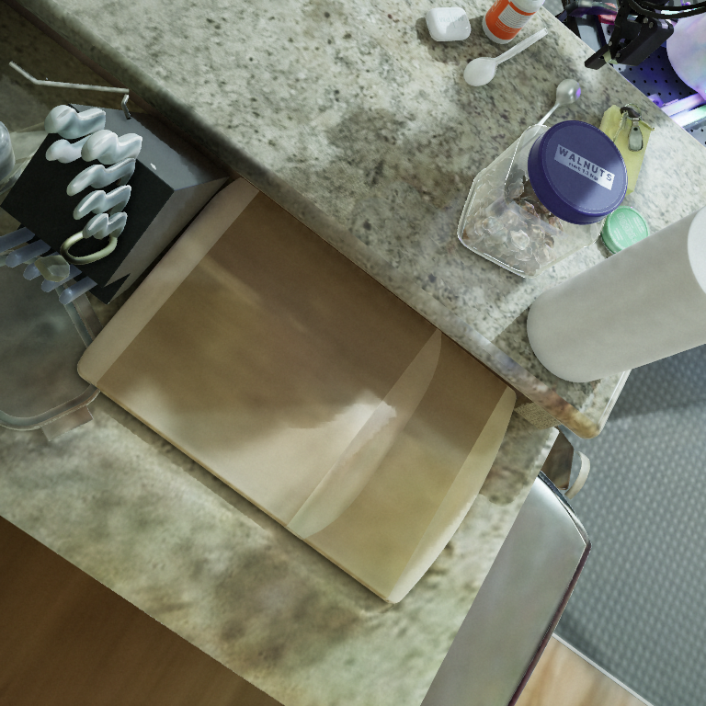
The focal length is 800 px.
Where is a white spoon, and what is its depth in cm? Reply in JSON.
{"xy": [478, 72], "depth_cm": 105.7}
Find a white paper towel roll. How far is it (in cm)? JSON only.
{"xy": [658, 277], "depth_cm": 78.0}
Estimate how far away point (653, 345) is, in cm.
84.3
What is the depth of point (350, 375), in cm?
101.1
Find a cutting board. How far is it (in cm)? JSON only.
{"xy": [350, 408], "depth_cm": 100.1}
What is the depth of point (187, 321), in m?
0.96
